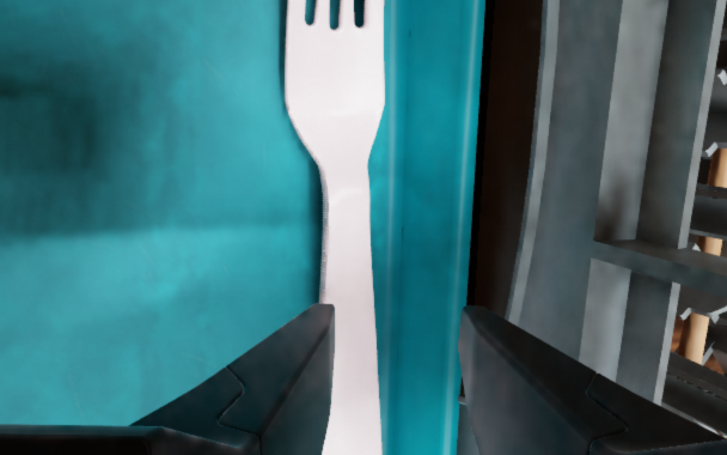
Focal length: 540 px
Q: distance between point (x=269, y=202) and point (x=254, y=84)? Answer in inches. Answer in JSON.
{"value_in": 1.1}

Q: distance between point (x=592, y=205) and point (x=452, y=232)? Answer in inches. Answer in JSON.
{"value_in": 1.5}

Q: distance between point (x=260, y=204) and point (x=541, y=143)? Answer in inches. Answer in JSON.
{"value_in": 2.5}

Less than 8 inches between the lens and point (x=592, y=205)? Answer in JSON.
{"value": true}

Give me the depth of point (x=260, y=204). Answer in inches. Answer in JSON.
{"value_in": 5.0}

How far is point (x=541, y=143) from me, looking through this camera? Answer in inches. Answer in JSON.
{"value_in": 4.5}

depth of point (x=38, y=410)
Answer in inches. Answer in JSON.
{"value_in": 4.5}

